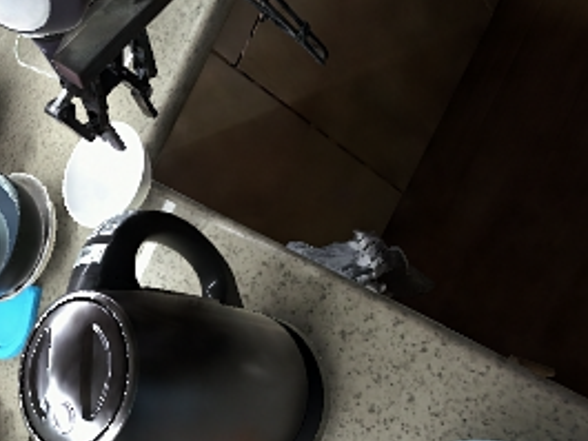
### camera distance: the spot at pixel (351, 91) less than the kettle located at (194, 384)? Write 1 for yes and 0 for no.
0

### Give the depth of the spot at pixel (507, 94) relative to the camera. Roughly is fine.
about 154 centimeters

### Which of the two, the spot at pixel (473, 154) or the spot at pixel (573, 437), is further from the camera?
the spot at pixel (473, 154)

### Which lies at a shorter distance from the camera: the spot at pixel (316, 329) or the spot at pixel (500, 196)?
the spot at pixel (316, 329)

### What's the length of the vector from the spot at pixel (473, 154) to the spot at pixel (500, 196)? Roughly is fine.
about 11 centimeters

### please estimate depth for the spot at pixel (322, 320)
Roughly is fine.
about 66 centimeters

### Could you work out the distance between the spot at pixel (573, 437) and the kettle located at (194, 384)? Roughly is fine.
about 28 centimeters

### Can you measure the spot at pixel (316, 329) to the spot at pixel (507, 94)? Roughly is fine.
about 105 centimeters

